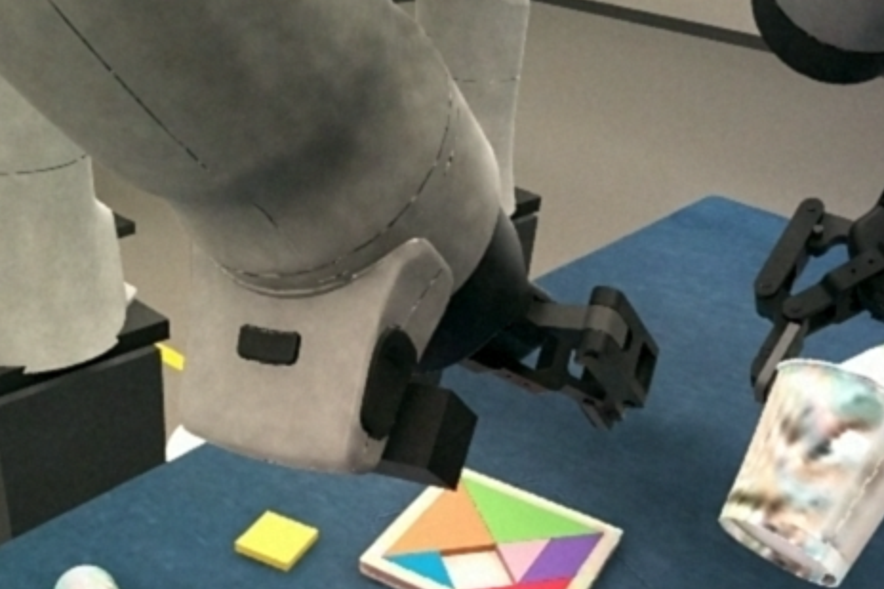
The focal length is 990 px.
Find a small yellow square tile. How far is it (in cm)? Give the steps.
Pixel: (275, 538)
Edge pixels: (249, 529), (304, 551)
Size in pixels = √((304 − 249)² + (551 − 529)²) = 59 px
Actual size ≈ 3.6 cm
Depth = focal length × actual size ÷ size in pixels = 990 × 3.6 ÷ 59 = 60.4 cm
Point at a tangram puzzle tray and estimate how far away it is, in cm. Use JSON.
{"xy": [408, 582], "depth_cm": 55.8}
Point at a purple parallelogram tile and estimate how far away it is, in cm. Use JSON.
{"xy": [557, 557], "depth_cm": 58.7}
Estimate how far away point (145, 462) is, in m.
0.818
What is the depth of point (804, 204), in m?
0.501
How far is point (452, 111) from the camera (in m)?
0.270
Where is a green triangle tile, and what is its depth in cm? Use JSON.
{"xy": [505, 507], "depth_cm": 62.4}
